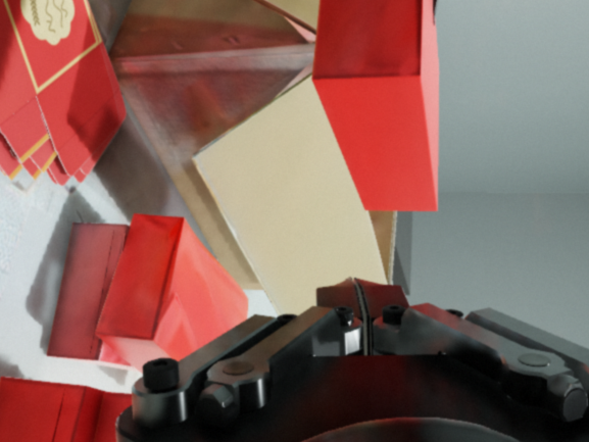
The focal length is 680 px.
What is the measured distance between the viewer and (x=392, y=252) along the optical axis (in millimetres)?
869

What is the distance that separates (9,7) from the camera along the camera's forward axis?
16.96 inches

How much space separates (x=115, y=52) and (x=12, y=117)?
0.149 metres

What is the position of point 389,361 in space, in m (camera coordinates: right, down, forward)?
(0.019, 0.028, 0.138)

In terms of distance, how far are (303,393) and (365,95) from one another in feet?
0.574

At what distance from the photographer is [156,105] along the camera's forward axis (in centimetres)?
59.6

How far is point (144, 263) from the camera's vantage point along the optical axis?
1.638 feet

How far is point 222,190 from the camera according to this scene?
1.726ft

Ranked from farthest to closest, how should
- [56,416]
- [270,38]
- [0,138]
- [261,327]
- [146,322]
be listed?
1. [270,38]
2. [146,322]
3. [0,138]
4. [56,416]
5. [261,327]

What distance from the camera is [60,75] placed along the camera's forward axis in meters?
0.487

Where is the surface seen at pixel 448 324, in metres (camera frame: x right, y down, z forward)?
(0.031, 0.021, 0.139)

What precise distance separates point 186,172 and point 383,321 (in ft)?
1.756

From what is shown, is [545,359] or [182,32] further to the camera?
[182,32]

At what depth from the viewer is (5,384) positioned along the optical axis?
1.032ft

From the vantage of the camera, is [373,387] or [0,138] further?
[0,138]

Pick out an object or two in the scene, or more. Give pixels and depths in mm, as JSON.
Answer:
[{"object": "closed red box", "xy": [100, 244], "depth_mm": 514}, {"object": "flattened red cartons", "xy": [48, 45], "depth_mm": 472}]

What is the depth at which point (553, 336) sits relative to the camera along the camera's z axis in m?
0.131

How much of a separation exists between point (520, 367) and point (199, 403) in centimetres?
5.4
